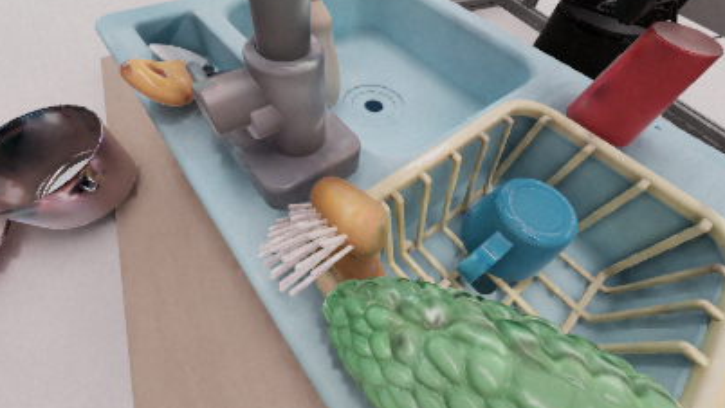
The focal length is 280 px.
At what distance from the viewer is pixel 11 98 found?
309 millimetres

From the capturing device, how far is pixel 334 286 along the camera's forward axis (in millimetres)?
103

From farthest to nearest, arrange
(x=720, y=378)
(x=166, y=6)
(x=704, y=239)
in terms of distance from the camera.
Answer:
(x=166, y=6), (x=704, y=239), (x=720, y=378)

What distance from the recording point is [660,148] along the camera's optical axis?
16.8cm

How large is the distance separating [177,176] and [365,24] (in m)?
0.257

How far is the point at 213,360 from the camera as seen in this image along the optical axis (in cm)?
18.7

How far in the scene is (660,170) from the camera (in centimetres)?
15.7

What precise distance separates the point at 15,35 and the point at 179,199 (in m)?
0.381

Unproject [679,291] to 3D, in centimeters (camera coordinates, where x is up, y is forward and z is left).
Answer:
(-4.5, 13.8, -16.1)

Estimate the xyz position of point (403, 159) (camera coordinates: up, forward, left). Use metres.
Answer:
(0.024, 0.148, -0.022)

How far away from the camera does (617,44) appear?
0.921ft

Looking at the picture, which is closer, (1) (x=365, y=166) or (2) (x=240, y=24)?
(1) (x=365, y=166)

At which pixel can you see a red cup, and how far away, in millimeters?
(651, 78), 135 millimeters

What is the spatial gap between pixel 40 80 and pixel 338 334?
481 mm

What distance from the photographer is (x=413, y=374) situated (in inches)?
2.38

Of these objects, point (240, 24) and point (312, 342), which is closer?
point (312, 342)

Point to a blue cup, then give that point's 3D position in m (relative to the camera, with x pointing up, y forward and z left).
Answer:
(540, 219), at (-0.008, 0.148, -0.096)

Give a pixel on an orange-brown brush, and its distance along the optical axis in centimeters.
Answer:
(347,231), 8.4 centimeters

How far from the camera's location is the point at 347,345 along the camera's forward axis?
71mm

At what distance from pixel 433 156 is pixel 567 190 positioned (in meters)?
0.109

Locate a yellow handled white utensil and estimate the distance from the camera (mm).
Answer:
(161, 87), 131 mm
